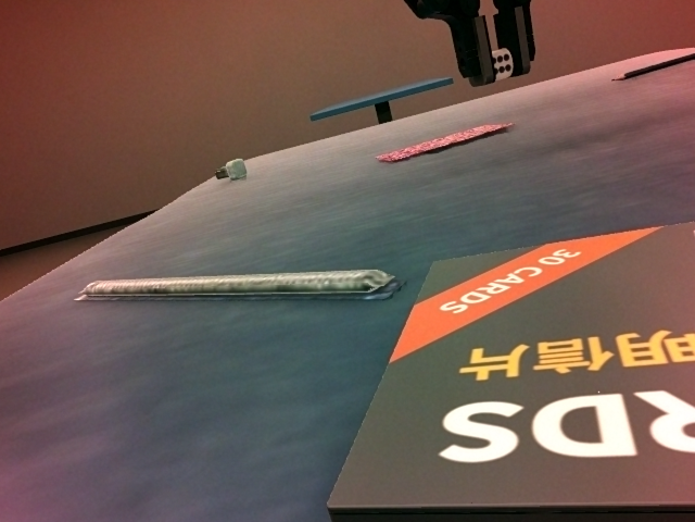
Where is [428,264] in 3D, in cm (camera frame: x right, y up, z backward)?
(3.0, -0.1, -21.3)

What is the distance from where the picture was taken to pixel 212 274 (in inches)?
11.17

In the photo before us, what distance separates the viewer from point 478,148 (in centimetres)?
44.7

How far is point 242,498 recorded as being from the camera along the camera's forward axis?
11.0 cm

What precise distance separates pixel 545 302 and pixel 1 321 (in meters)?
0.291

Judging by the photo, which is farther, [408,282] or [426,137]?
[426,137]

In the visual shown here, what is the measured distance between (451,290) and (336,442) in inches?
1.72

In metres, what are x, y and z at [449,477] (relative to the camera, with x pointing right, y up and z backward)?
(0.013, -0.028, -0.075)

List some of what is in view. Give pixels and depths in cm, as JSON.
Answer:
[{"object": "long thin tube", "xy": [370, 288], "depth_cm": 19.5}, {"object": "red card", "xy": [438, 143], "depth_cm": 51.5}, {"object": "dark pencil", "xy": [630, 73], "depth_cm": 64.1}]

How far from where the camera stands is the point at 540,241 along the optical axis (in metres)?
0.205

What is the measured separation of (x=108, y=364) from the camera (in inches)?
7.86

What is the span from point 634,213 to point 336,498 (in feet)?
0.571

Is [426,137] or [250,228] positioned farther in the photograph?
[426,137]

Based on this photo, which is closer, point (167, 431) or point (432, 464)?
point (432, 464)

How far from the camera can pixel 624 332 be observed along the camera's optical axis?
9.8 cm

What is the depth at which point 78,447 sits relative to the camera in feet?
0.483

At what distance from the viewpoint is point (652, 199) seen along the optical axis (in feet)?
0.715
